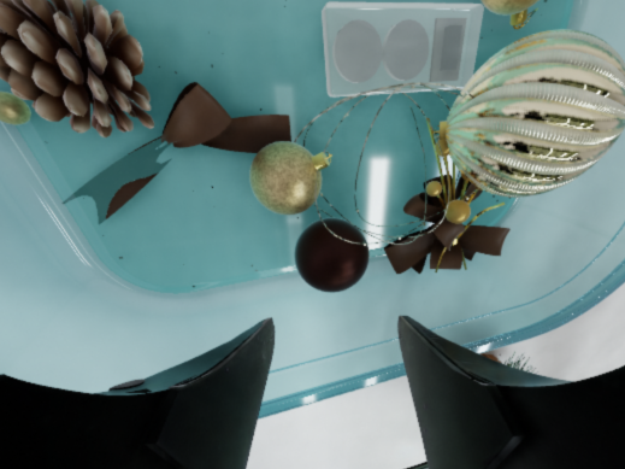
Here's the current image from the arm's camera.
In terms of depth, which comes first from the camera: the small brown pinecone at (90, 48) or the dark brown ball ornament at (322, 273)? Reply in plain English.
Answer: The nearer one is the small brown pinecone.
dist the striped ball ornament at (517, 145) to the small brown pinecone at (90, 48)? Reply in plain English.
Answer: It comes to 169 millimeters.
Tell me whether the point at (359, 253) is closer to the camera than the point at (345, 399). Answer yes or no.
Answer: Yes.
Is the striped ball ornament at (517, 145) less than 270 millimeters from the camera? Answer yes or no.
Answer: Yes.
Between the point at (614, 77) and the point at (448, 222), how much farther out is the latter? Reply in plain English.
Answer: 65 millimeters behind.
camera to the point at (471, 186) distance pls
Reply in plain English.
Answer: Close to 179 millimeters.
